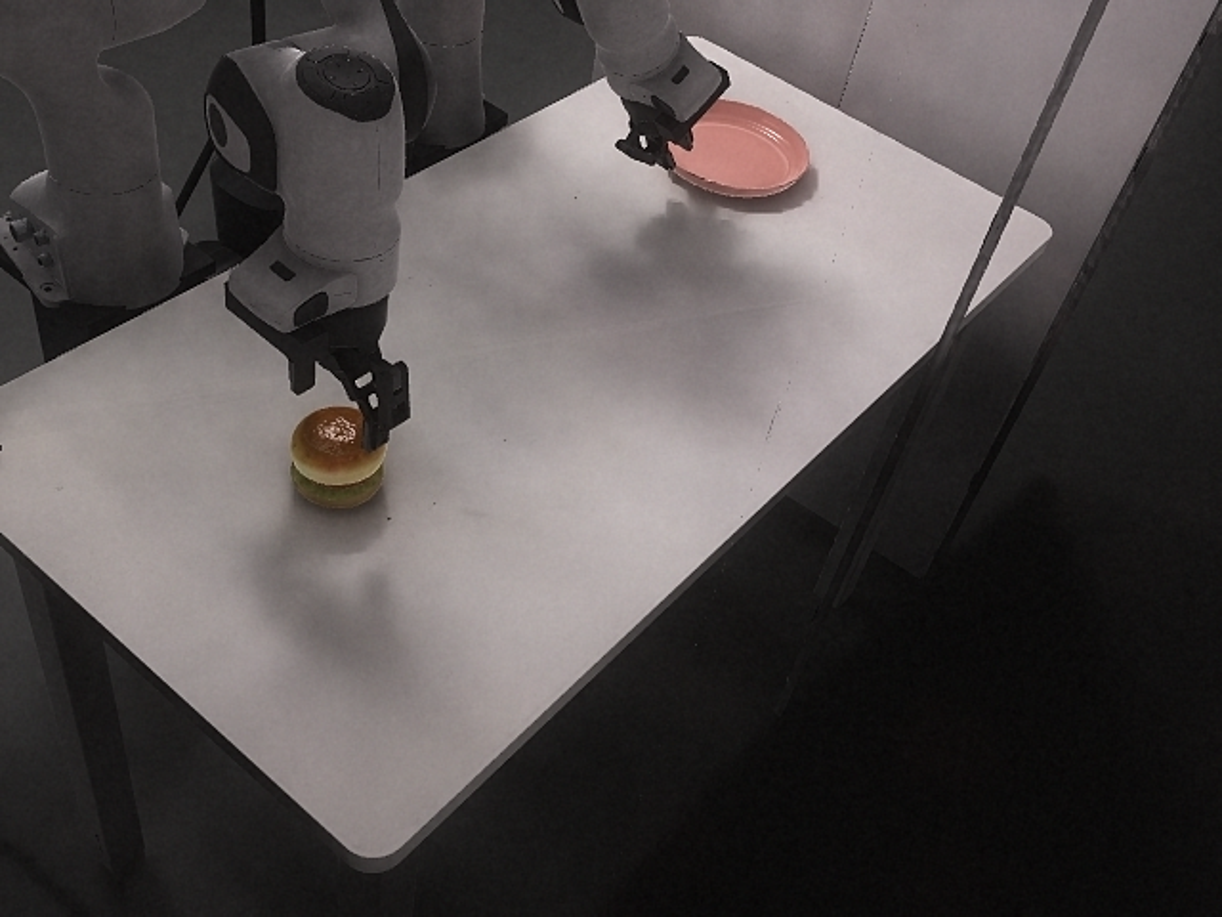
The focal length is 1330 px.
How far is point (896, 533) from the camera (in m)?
2.231
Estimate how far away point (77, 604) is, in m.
1.080
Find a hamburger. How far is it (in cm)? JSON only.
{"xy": [335, 459], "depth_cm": 114.7}
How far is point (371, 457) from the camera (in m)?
1.163
